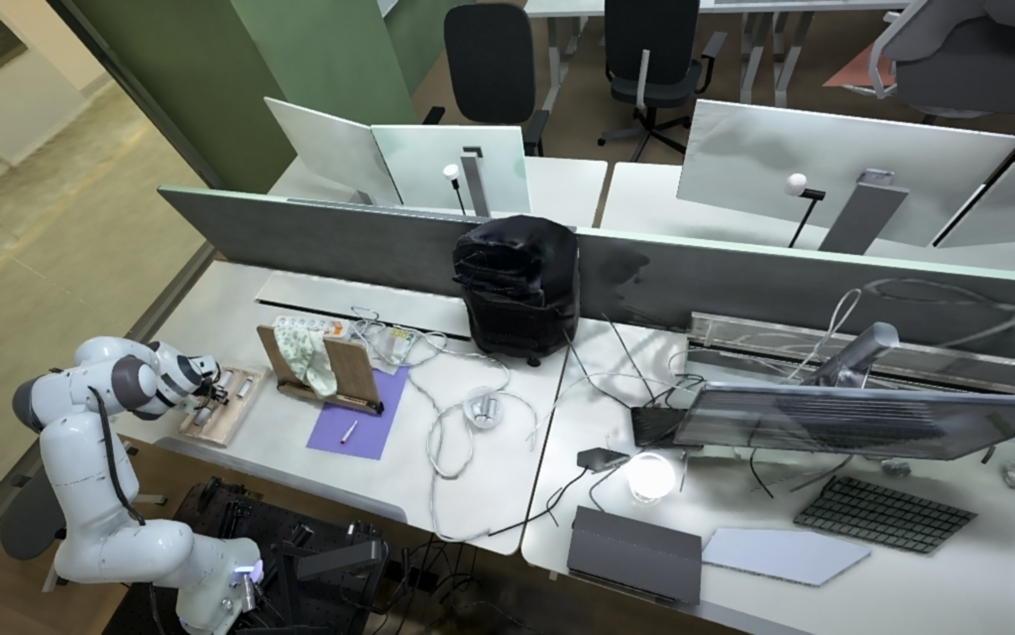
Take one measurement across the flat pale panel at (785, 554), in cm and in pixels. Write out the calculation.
Physical span ≈ 11.2 cm
Edge pixels: (781, 578), (791, 530)
Apparent span = sqrt((791 - 781)^2 + (578 - 530)^2) = 49 px
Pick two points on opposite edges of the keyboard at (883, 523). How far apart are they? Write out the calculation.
Physical span ≈ 13.8 cm
Edge pixels: (879, 543), (892, 489)
Apparent span = sqrt((892 - 879)^2 + (543 - 489)^2) = 56 px
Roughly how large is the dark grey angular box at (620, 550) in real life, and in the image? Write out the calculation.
Physical span ≈ 30.6 cm
Edge pixels: (571, 538), (701, 571)
Apparent span = sqrt((701 - 571)^2 + (571 - 538)^2) = 134 px
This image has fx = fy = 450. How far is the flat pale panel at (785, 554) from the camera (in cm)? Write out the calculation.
Distance from the camera = focal length * physical span / apparent span = 450 * 11.2 / 49 = 102.9 cm
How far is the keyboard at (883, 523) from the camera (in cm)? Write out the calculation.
Distance from the camera = focal length * physical span / apparent span = 450 * 13.8 / 56 = 110.9 cm
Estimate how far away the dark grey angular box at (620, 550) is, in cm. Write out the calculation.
Distance from the camera = focal length * physical span / apparent span = 450 * 30.6 / 134 = 102.8 cm
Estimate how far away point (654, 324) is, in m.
1.487
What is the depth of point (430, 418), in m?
1.420
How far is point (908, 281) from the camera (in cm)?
104.6
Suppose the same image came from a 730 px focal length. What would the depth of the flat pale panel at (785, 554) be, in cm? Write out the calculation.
Distance from the camera = focal length * physical span / apparent span = 730 * 11.2 / 49 = 166.9 cm
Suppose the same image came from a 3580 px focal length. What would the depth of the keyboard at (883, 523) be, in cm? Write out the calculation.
Distance from the camera = focal length * physical span / apparent span = 3580 * 13.8 / 56 = 882.2 cm
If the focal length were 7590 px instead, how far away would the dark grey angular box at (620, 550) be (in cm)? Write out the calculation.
Distance from the camera = focal length * physical span / apparent span = 7590 * 30.6 / 134 = 1733.2 cm
